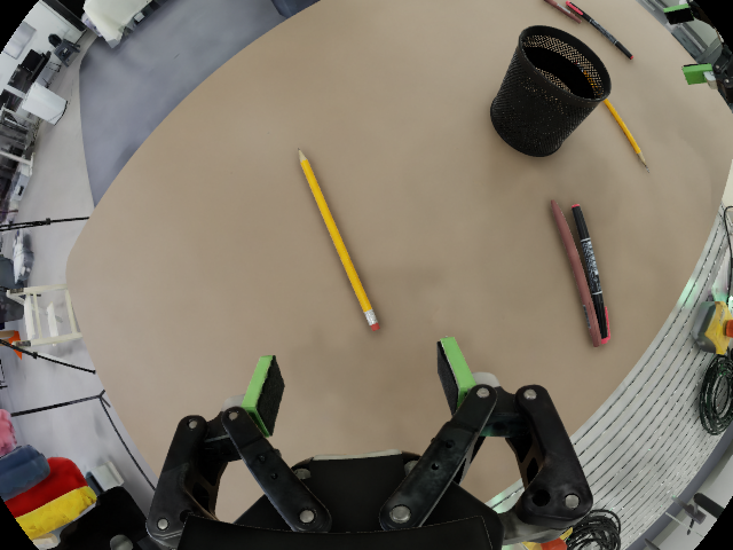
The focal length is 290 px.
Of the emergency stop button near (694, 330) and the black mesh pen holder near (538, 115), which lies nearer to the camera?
the black mesh pen holder
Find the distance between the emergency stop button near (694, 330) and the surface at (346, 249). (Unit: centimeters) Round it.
64 centimeters
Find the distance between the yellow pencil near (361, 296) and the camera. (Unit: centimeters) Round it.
24 centimeters
